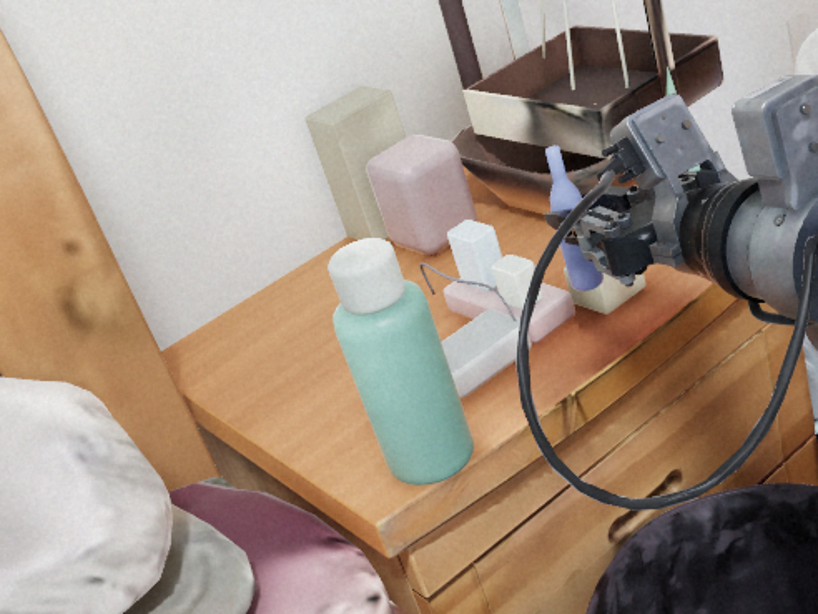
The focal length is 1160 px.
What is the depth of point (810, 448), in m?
1.076
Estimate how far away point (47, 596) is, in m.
0.656
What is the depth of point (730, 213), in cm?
62.2
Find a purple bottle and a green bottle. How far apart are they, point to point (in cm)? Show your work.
Purple bottle: pixel (561, 185), depth: about 78.6 cm
Green bottle: pixel (403, 416), depth: about 76.1 cm
Difference across the image: about 18.8 cm
Depth difference = 78.6 - 76.1 = 2.5 cm
Distance = sqrt(difference across the image^2 + depth difference^2) = sqrt(18.8^2 + 2.5^2) = 19.0 cm
